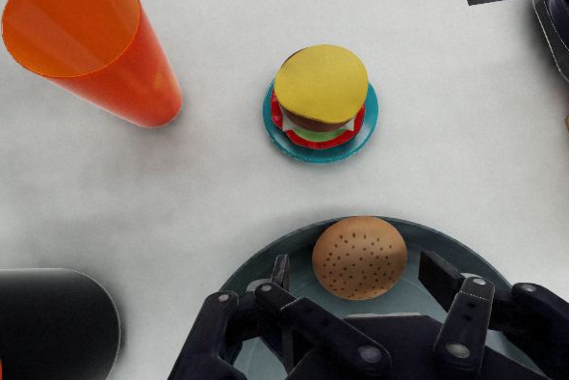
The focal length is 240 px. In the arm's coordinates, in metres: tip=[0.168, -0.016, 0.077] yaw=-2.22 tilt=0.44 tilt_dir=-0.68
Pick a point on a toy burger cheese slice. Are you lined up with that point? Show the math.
Toy burger cheese slice: pixel (328, 93)
Going straight down, the gripper lands at: (348, 256)
Offset right in the picture ≈ -0.013 m
Offset up in the picture ≈ 0.116 m
Picture right, in the arm's axes = (cos(yaw), sin(yaw)) = (cos(-2.22), sin(-2.22)) = (-0.605, -0.797)
Picture up, in the arm's axes = (-sin(yaw), cos(yaw)) = (0.797, -0.605)
Move = offset right * picture right + offset up * picture up = -0.013 * (-0.605, -0.797) + 0.116 * (0.797, -0.605) = (0.100, -0.060) m
New position = tip + move = (0.168, -0.016) + (0.100, -0.060) = (0.268, -0.076) m
Distance to move = sqrt(0.100^2 + (-0.060)^2) = 0.117 m
Lined up (within 0.02 m)? 0.117 >= 0.02, so no
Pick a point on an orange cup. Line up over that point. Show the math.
Orange cup: pixel (62, 4)
Going straight down, the gripper lands at: (348, 256)
Offset right in the picture ≈ -0.189 m
Offset up in the picture ≈ 0.168 m
Picture right, in the arm's axes = (cos(yaw), sin(yaw)) = (cos(-2.22), sin(-2.22)) = (-0.605, -0.797)
Picture up, in the arm's axes = (-sin(yaw), cos(yaw)) = (0.797, -0.605)
Move = offset right * picture right + offset up * picture up = -0.189 * (-0.605, -0.797) + 0.168 * (0.797, -0.605) = (0.248, 0.049) m
New position = tip + move = (0.168, -0.016) + (0.248, 0.049) = (0.416, 0.033) m
Distance to move = sqrt(0.248^2 + 0.049^2) = 0.253 m
Lined up to begin with (within 0.02 m)? 0.253 >= 0.02, so no
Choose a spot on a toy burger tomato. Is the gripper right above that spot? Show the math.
Toy burger tomato: pixel (297, 139)
Going straight down, the gripper lands at: (348, 256)
Offset right in the picture ≈ -0.036 m
Offset up in the picture ≈ 0.094 m
Picture right, in the arm's axes = (cos(yaw), sin(yaw)) = (cos(-2.22), sin(-2.22)) = (-0.605, -0.797)
Picture up, in the arm's axes = (-sin(yaw), cos(yaw)) = (0.797, -0.605)
Move = offset right * picture right + offset up * picture up = -0.036 * (-0.605, -0.797) + 0.094 * (0.797, -0.605) = (0.097, -0.028) m
New position = tip + move = (0.168, -0.016) + (0.097, -0.028) = (0.265, -0.044) m
Distance to move = sqrt(0.097^2 + (-0.028)^2) = 0.101 m
Lined up (within 0.02 m)? 0.101 >= 0.02, so no
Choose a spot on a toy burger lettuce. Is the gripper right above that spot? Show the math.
Toy burger lettuce: pixel (333, 134)
Going straight down, the gripper lands at: (348, 256)
Offset right in the picture ≈ -0.008 m
Offset up in the picture ≈ 0.095 m
Picture right, in the arm's axes = (cos(yaw), sin(yaw)) = (cos(-2.22), sin(-2.22)) = (-0.605, -0.797)
Picture up, in the arm's axes = (-sin(yaw), cos(yaw)) = (0.797, -0.605)
Move = offset right * picture right + offset up * picture up = -0.008 * (-0.605, -0.797) + 0.095 * (0.797, -0.605) = (0.081, -0.051) m
New position = tip + move = (0.168, -0.016) + (0.081, -0.051) = (0.249, -0.067) m
Distance to move = sqrt(0.081^2 + (-0.051)^2) = 0.096 m
Lined up (within 0.02 m)? 0.096 >= 0.02, so no
